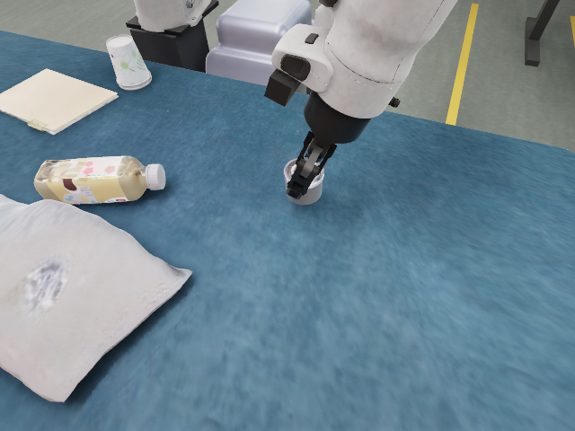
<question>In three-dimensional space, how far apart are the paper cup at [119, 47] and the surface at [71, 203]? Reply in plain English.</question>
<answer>As the crow flies, the paper cup at [119, 47] to the surface at [71, 203] is 345 millimeters.</answer>
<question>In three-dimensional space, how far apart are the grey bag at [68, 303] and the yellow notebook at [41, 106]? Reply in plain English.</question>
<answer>As the crow flies, the grey bag at [68, 303] to the yellow notebook at [41, 106] is 511 millimeters.</answer>
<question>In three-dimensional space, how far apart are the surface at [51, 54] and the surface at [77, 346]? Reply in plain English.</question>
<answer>As the crow flies, the surface at [51, 54] to the surface at [77, 346] is 798 millimeters.</answer>
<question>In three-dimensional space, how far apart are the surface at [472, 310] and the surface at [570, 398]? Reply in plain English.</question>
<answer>As the crow flies, the surface at [472, 310] to the surface at [570, 398] is 125 millimeters.</answer>
